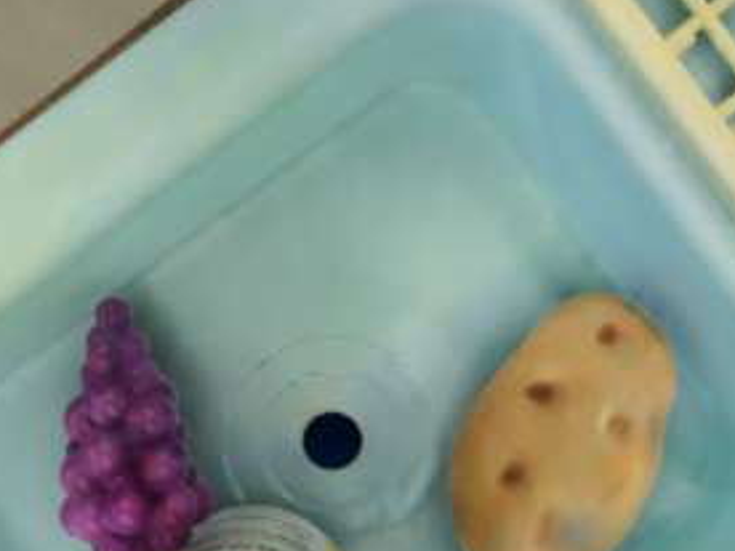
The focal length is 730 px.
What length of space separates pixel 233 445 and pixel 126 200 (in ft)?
0.30

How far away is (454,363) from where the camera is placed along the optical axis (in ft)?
0.73

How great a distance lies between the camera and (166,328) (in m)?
0.22

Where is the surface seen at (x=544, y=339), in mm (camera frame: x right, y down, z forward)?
(47, 17, 197)

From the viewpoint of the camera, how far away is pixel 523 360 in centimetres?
19.6

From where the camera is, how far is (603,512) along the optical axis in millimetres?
188

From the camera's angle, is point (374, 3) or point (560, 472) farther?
point (560, 472)

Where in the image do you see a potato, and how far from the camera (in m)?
(613, 389), 0.188 m

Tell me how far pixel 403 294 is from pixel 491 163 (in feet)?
0.15

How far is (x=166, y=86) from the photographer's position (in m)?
0.16

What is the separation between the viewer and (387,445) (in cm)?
22.3

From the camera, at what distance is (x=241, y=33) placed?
15.9 centimetres

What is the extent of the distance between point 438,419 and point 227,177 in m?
0.10

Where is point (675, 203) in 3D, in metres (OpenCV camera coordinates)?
(0.068, -0.016, 0.166)

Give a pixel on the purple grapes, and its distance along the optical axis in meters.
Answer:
[121,472], 0.181 meters

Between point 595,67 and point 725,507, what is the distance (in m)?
0.13

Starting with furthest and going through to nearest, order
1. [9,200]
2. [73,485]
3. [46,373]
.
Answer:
[46,373], [73,485], [9,200]

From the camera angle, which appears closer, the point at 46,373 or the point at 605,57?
the point at 605,57

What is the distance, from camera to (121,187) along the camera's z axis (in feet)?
0.52
